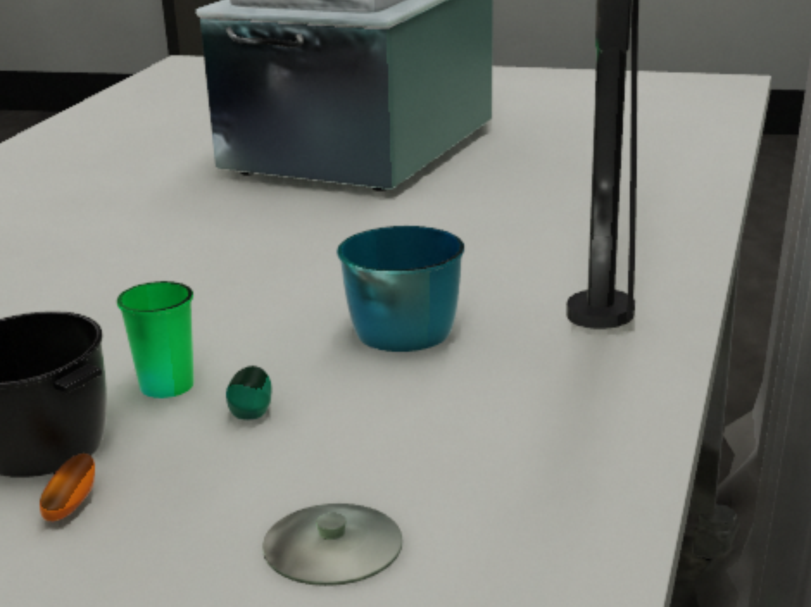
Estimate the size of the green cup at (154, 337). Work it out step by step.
True size ≈ 9.5 cm
Edges: (154, 281), (154, 398)
Size in pixels = 398 - 281 = 117 px
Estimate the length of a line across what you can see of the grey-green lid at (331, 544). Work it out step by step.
True size ≈ 9.1 cm
Edges: (262, 544), (402, 544)
Size in pixels = 402 - 262 = 140 px
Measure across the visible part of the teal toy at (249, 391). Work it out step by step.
True size ≈ 4.4 cm
Edges: (249, 366), (249, 420)
Size in pixels = 420 - 366 = 54 px
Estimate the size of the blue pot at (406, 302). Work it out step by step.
True size ≈ 9.6 cm
Edges: (345, 288), (458, 288)
Size in pixels = 458 - 345 = 113 px
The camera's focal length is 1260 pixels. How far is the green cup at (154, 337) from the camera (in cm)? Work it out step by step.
Depth = focal length × true size / size in pixels = 1260 × 9.5 / 117 = 102.3 cm
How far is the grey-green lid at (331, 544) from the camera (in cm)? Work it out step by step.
Depth = focal length × true size / size in pixels = 1260 × 9.1 / 140 = 81.9 cm
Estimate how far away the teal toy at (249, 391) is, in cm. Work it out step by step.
Depth = focal length × true size / size in pixels = 1260 × 4.4 / 54 = 102.7 cm
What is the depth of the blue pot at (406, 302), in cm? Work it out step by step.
Depth = focal length × true size / size in pixels = 1260 × 9.6 / 113 = 107.0 cm
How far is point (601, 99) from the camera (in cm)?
101.1
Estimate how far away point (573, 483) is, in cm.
87.3
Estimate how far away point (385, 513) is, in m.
0.850
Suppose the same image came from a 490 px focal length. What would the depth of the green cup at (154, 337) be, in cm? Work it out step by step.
Depth = focal length × true size / size in pixels = 490 × 9.5 / 117 = 39.8 cm
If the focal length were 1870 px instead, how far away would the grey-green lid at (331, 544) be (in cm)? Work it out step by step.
Depth = focal length × true size / size in pixels = 1870 × 9.1 / 140 = 121.5 cm
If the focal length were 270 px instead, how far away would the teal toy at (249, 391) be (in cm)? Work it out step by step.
Depth = focal length × true size / size in pixels = 270 × 4.4 / 54 = 22.0 cm
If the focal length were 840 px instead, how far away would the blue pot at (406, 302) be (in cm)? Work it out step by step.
Depth = focal length × true size / size in pixels = 840 × 9.6 / 113 = 71.4 cm
